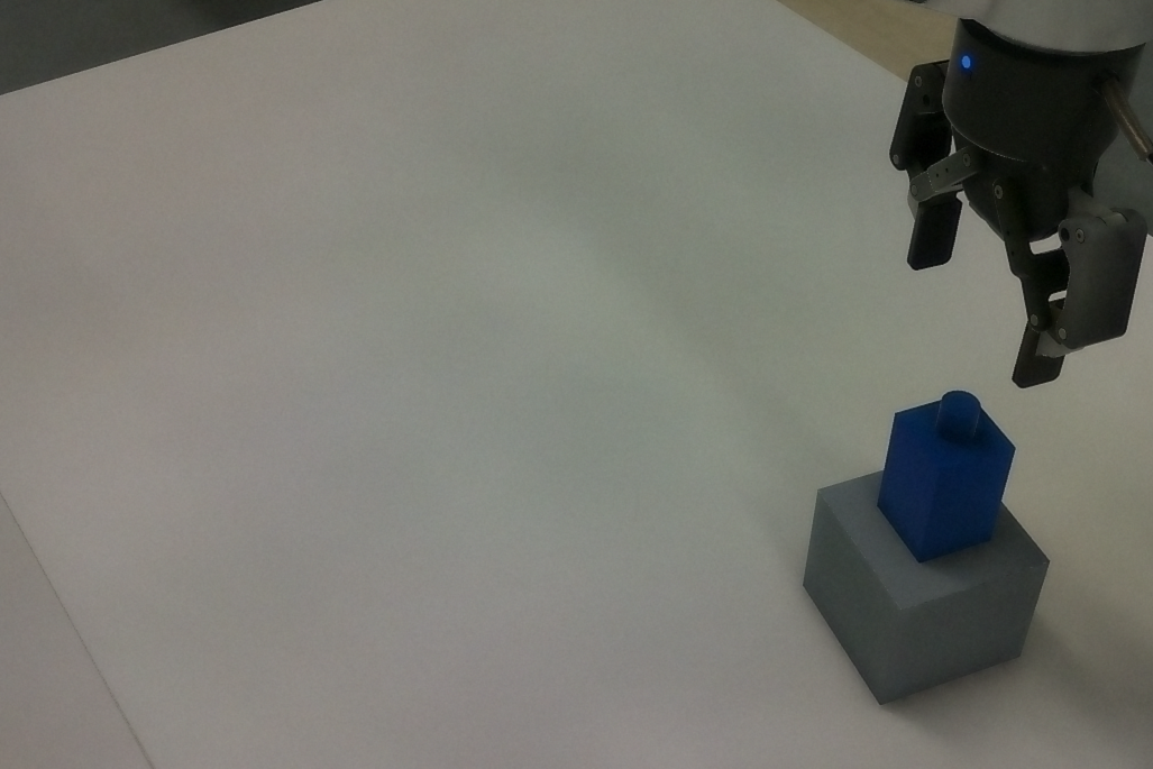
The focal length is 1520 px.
**Estimate the blue block near (960,484)'s real width, not how big it looks in the image. Reply in plain English.**
It's about 6.2 cm across.

